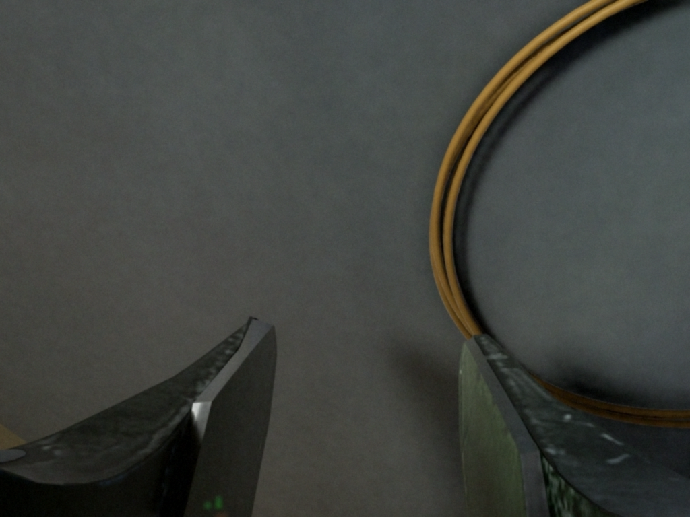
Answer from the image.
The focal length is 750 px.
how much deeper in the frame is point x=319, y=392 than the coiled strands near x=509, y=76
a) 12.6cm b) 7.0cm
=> b) 7.0cm
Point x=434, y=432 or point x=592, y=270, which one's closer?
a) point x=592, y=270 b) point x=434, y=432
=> a) point x=592, y=270
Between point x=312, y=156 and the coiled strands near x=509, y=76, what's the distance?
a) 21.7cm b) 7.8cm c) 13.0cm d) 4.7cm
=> d) 4.7cm
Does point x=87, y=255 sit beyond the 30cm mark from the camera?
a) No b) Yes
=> a) No
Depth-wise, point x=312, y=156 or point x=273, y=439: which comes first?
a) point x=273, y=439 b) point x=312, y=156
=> b) point x=312, y=156
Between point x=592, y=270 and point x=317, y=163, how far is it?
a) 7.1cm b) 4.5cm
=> a) 7.1cm
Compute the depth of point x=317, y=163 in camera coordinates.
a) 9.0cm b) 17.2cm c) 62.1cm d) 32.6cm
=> b) 17.2cm
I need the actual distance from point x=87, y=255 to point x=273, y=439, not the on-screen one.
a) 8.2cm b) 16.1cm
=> a) 8.2cm
